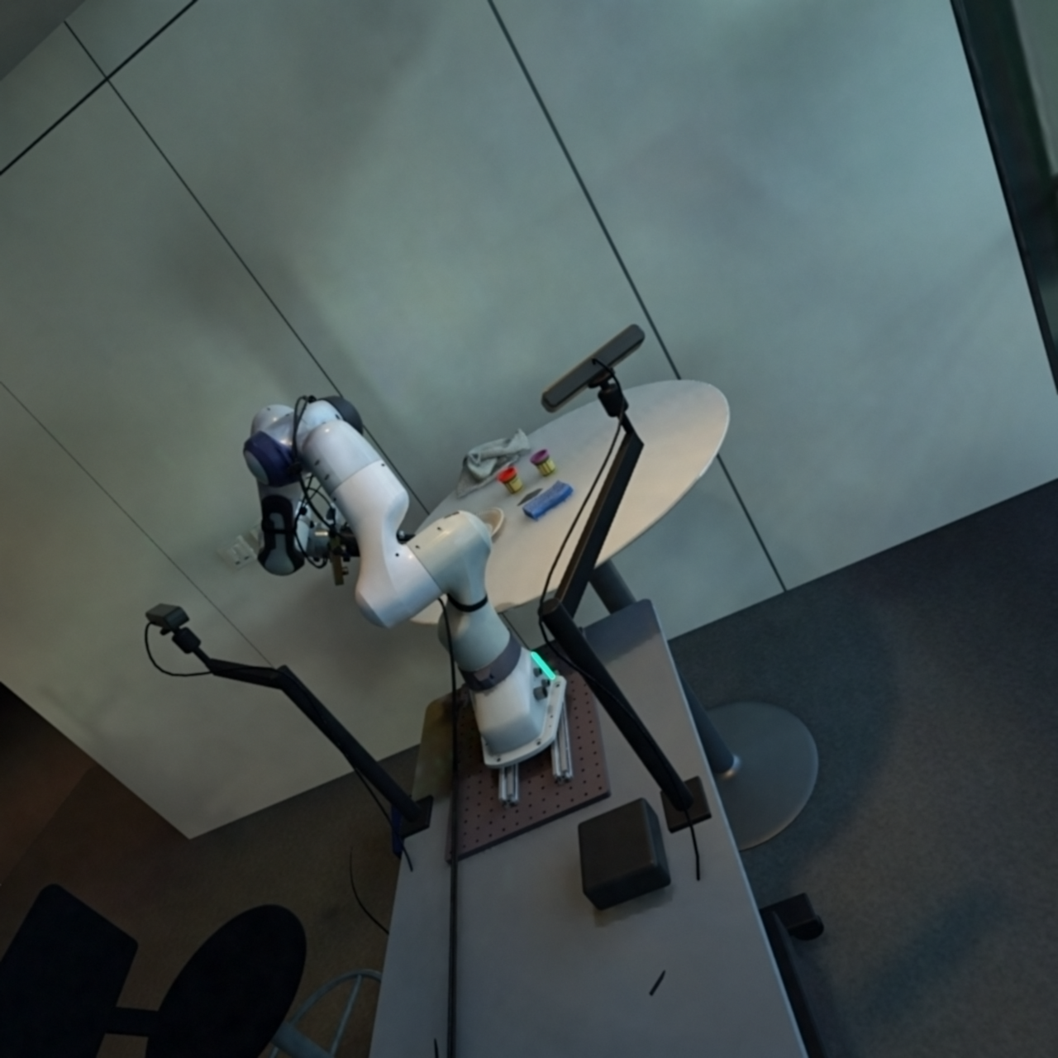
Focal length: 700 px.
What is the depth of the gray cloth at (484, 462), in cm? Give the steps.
Real size ≈ 23.0 cm
Opposite edges: (458, 480), (525, 436)
Apparent size = √((525 - 458)² + (480 - 436)²) = 80 px
Depth = focal length × real size / apparent size = 700 × 23.0 / 80 = 201.2 cm
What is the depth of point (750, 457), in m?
2.360
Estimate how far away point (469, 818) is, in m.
1.205
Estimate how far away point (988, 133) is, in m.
1.874
